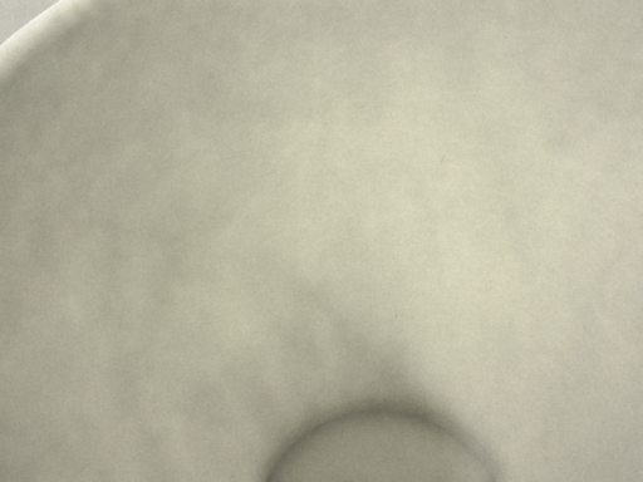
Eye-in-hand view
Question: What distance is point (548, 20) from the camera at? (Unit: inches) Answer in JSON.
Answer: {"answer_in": 3.2}

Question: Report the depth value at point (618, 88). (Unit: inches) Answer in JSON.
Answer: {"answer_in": 3.2}

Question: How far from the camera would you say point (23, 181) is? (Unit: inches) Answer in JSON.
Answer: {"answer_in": 2.7}

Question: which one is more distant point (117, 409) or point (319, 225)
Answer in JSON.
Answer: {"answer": "point (319, 225)"}

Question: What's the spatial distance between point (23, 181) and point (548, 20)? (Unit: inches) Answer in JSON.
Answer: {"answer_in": 2.4}

